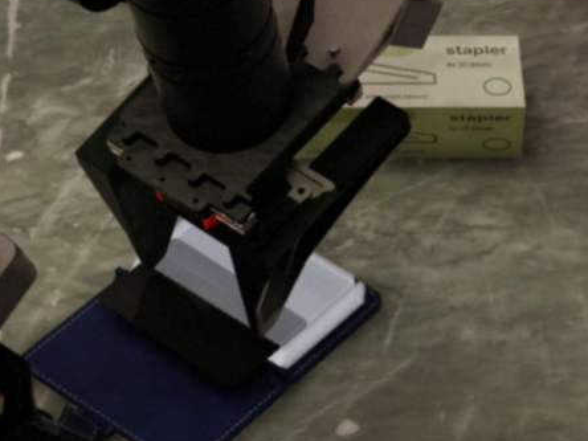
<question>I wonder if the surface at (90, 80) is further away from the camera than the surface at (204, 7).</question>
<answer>yes</answer>
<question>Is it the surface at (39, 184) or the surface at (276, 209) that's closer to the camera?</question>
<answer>It's the surface at (276, 209).</answer>
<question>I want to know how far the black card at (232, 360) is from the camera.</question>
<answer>114.5cm, roughly.</answer>
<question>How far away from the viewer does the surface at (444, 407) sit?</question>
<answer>About 114.6cm from the camera.</answer>
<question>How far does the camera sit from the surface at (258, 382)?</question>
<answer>The surface at (258, 382) sits about 115.3cm away.</answer>
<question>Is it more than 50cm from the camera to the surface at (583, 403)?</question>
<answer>yes</answer>
